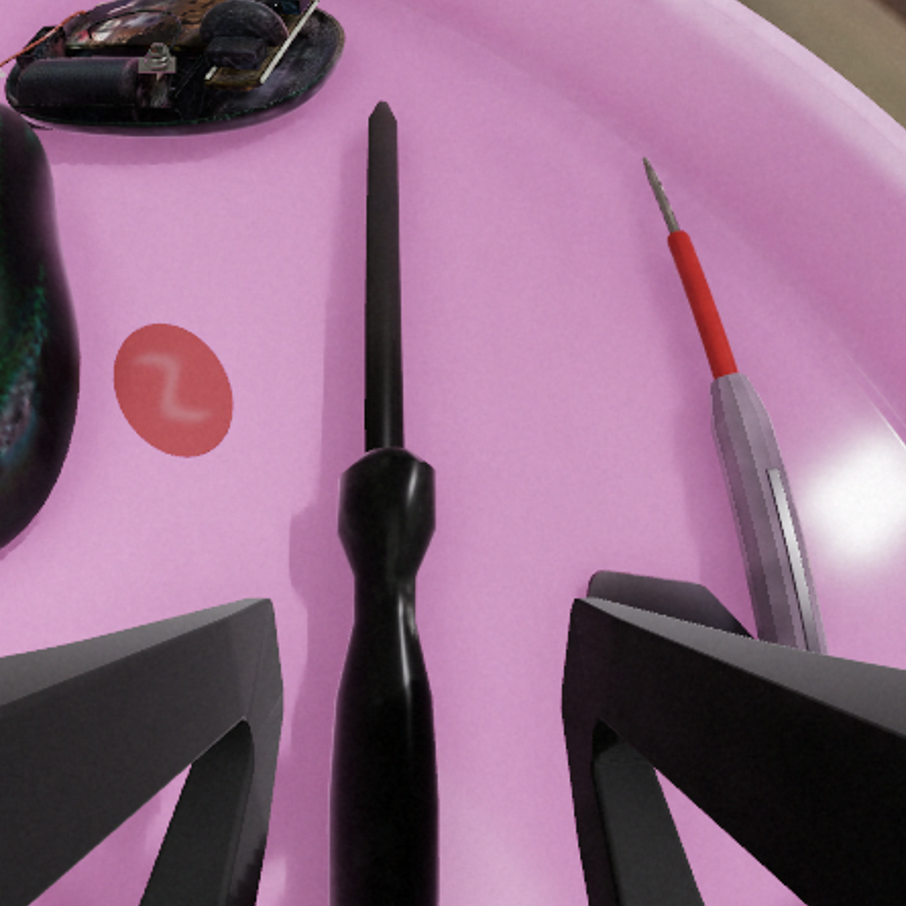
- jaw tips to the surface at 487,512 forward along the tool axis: 38 mm
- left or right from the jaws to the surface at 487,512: Right
